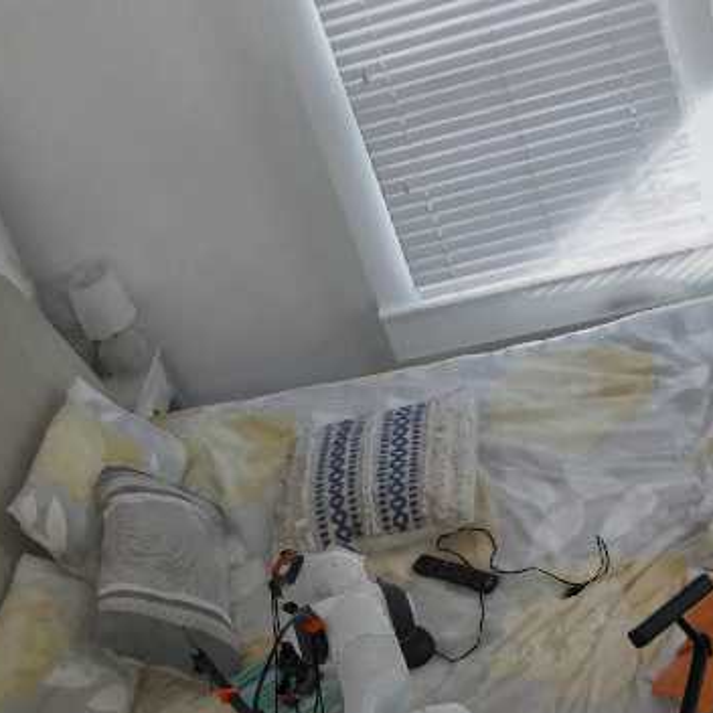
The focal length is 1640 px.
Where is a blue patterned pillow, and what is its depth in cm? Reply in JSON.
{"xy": [395, 452], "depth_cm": 379.6}
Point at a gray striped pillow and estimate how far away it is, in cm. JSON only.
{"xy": [163, 588], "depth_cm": 359.2}
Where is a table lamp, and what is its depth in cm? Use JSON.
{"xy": [120, 355], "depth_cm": 472.5}
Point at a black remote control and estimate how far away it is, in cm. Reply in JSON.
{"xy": [426, 570], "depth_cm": 357.9}
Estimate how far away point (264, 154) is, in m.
4.49
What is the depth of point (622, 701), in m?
3.07
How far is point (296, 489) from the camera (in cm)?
384.9
